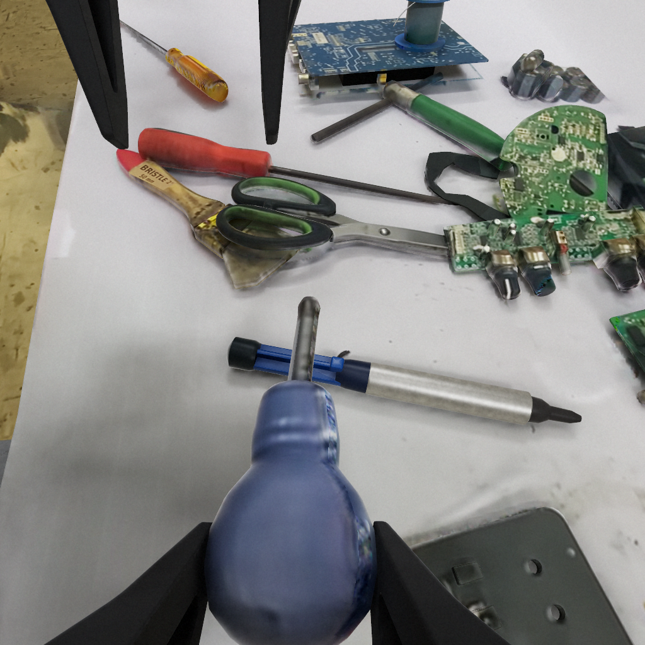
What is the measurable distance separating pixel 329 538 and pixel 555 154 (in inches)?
12.78

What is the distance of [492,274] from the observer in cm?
28.4

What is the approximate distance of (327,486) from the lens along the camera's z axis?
0.312 ft

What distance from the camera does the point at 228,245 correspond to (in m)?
0.286

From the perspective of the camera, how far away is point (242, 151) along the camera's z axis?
1.072 ft

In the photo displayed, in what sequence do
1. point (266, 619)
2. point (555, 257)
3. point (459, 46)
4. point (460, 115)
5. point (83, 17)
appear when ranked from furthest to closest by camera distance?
1. point (459, 46)
2. point (460, 115)
3. point (555, 257)
4. point (83, 17)
5. point (266, 619)

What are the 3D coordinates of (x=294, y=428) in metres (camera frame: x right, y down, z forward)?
(-0.007, 0.025, 0.106)

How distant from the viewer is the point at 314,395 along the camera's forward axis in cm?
11.4

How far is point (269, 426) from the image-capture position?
0.356 ft

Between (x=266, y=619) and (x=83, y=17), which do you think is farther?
(x=83, y=17)

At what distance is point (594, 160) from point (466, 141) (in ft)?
0.303

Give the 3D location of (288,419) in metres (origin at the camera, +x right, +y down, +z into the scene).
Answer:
(-0.008, 0.023, 0.108)

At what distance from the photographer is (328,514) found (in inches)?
3.52

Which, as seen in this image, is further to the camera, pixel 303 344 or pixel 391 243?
pixel 391 243

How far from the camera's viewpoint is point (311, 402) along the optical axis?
0.112 m

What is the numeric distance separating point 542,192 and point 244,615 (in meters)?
0.317

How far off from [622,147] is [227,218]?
299 millimetres
